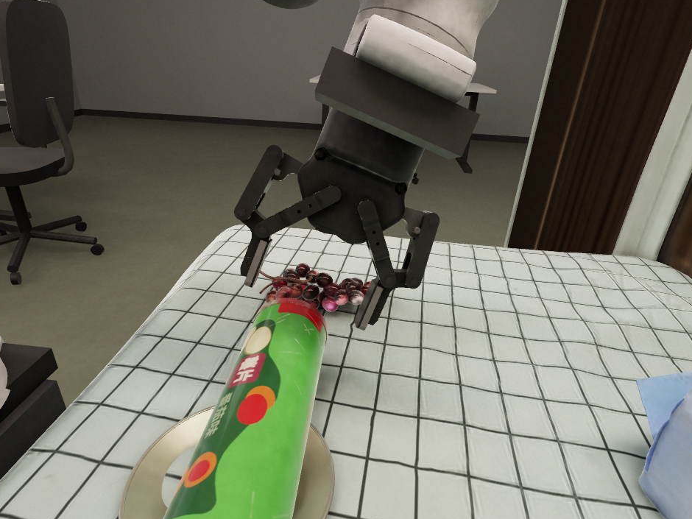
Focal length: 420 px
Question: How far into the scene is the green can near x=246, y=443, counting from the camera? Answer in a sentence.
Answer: I'd estimate 23.4cm.

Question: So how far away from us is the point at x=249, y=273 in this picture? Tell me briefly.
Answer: About 31.0cm from the camera.

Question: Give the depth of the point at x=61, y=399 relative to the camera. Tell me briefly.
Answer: Maybe 38.6cm.

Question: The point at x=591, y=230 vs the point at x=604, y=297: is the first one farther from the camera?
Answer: Yes.

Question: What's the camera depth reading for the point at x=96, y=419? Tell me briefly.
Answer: Estimated at 33.7cm.

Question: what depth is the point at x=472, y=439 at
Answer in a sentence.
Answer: The camera is 33.7cm from the point at x=472, y=439.

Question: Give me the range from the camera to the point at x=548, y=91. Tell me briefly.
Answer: 141.8cm from the camera.

